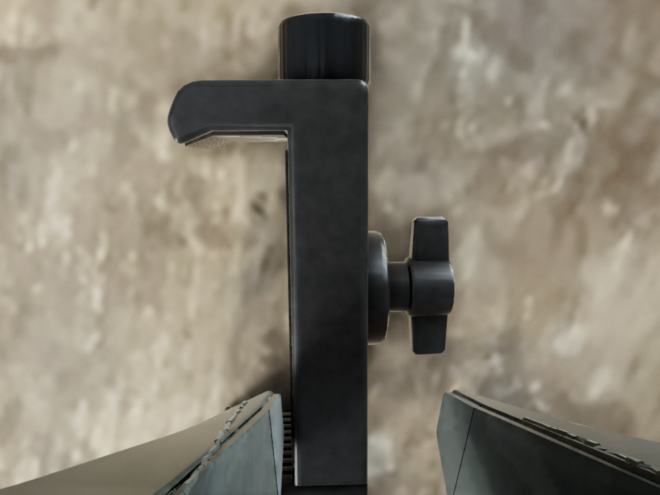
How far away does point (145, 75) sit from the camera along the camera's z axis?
11.2cm

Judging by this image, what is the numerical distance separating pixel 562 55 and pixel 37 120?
4.49 inches

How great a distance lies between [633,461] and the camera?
0.04m

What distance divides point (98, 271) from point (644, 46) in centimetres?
13.1

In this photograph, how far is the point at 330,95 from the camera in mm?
86

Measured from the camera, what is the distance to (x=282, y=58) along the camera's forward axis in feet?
0.31

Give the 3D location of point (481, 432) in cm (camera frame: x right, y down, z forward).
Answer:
(2.0, 2.5, 7.1)

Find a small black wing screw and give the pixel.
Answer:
(433, 292)

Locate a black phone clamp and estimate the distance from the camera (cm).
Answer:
[324, 401], 9.4 cm

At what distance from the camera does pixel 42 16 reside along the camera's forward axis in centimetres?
10.9

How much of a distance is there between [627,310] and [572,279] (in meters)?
0.02

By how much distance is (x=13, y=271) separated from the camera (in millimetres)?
118

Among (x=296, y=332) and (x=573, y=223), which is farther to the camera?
(x=573, y=223)

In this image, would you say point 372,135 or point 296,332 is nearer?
point 296,332

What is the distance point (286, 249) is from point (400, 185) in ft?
0.10

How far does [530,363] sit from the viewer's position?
128 millimetres

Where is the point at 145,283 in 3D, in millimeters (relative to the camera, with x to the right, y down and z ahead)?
(-42, 8, 119)

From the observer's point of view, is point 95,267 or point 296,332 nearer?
point 296,332

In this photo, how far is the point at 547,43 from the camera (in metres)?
0.12
